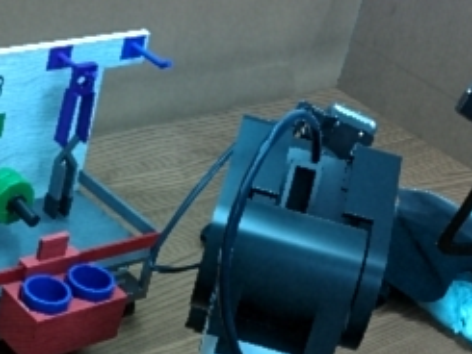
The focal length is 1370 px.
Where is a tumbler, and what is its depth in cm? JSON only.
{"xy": [93, 283], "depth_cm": 125.3}
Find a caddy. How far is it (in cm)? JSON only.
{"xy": [29, 335], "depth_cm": 119.0}
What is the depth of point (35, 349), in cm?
119.7
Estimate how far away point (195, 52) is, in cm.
170.9
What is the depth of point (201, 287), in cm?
70.2
